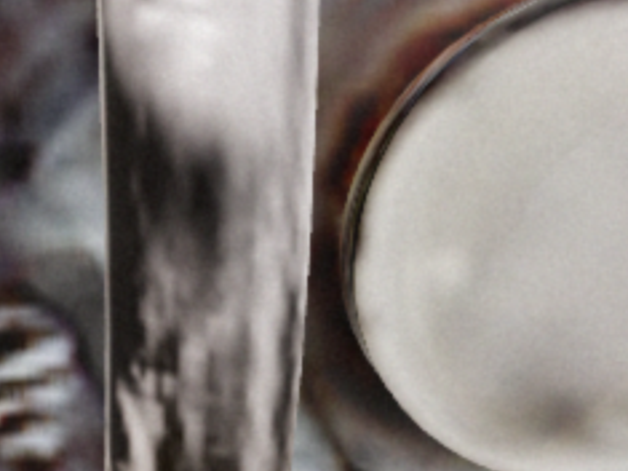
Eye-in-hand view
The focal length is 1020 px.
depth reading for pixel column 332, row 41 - 4.8 inches.
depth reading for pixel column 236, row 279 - 2.8 inches.
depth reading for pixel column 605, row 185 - 4.4 inches.
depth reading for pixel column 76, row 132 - 4.9 inches.
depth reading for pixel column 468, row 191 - 4.4 inches.
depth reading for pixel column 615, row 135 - 4.4 inches.
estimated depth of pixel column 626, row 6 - 4.4 inches.
